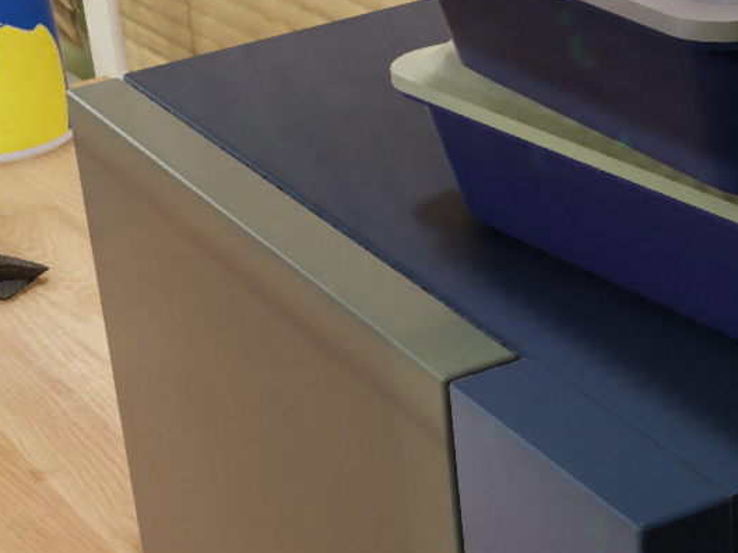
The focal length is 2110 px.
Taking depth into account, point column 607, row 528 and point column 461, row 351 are nine centimetres apart.
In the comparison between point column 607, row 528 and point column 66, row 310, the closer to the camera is point column 607, row 528.
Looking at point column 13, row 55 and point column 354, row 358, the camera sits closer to point column 354, row 358.
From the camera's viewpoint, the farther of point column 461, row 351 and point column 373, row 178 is point column 373, row 178.
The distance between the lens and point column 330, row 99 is eighty centimetres.
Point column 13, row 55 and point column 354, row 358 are ninety centimetres apart.
